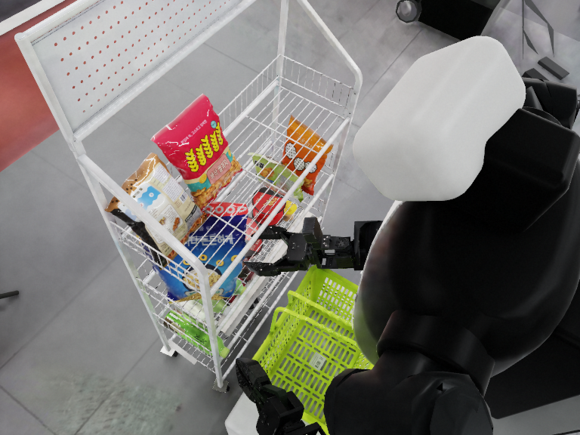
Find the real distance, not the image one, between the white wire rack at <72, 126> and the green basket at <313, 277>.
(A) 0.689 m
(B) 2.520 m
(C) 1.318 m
(A) 0.689 m

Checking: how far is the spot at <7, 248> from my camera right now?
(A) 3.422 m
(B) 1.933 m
(B) 1.933 m

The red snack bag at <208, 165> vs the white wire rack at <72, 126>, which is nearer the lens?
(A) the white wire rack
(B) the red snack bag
(A) the white wire rack

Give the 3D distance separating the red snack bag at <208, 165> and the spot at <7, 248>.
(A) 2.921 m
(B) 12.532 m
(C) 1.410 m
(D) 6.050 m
(C) 1.410 m

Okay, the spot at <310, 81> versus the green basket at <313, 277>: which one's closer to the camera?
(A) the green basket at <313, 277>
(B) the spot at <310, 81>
(A) the green basket at <313, 277>

